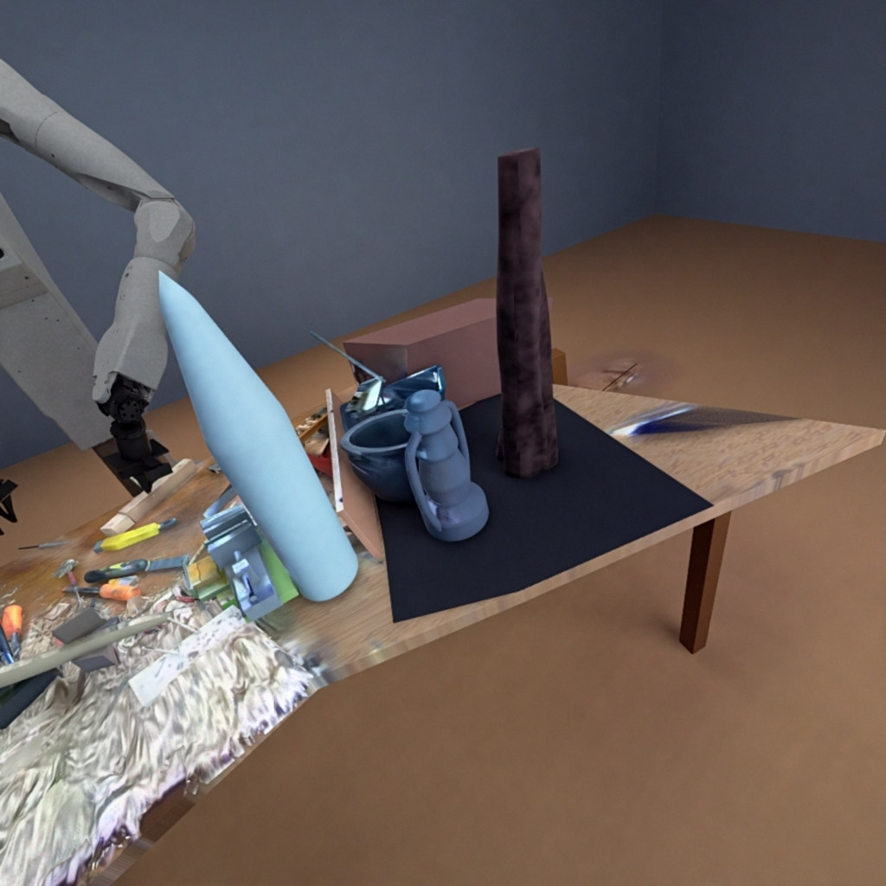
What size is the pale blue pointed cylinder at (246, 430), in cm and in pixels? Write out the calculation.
Actual span ≈ 50.7 cm
Opposite edges: (159, 294), (347, 587)
Span in pixels = √((347 - 159)² + (587 - 294)²) = 348 px
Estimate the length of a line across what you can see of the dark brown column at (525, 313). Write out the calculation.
Actual span ≈ 8.0 cm
Opposite edges: (495, 315), (548, 312)
Span in pixels = √((548 - 495)² + (315 - 312)²) = 53 px
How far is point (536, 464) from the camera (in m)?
0.915
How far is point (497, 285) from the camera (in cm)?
69.6
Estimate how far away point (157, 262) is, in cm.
100.7
